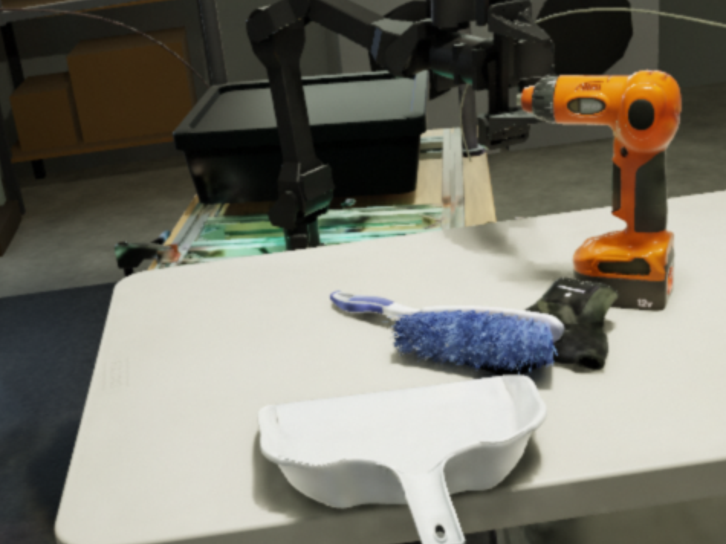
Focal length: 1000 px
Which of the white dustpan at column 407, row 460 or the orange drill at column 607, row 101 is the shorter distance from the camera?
the white dustpan

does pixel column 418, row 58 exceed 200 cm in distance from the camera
no

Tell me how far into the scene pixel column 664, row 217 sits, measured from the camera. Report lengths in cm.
108.6 cm

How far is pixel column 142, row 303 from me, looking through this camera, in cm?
125.4 cm

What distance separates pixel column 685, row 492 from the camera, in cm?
86.0 cm

